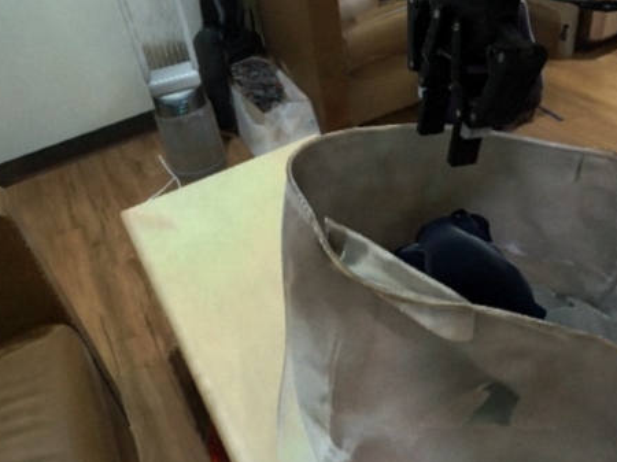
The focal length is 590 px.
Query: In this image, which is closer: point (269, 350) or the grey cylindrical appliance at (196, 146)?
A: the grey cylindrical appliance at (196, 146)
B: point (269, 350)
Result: B: point (269, 350)
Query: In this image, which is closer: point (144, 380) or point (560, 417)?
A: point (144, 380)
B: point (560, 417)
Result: B: point (560, 417)
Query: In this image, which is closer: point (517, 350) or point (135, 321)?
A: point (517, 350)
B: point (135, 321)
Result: A: point (517, 350)
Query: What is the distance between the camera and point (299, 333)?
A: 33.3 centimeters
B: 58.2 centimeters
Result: B: 58.2 centimeters
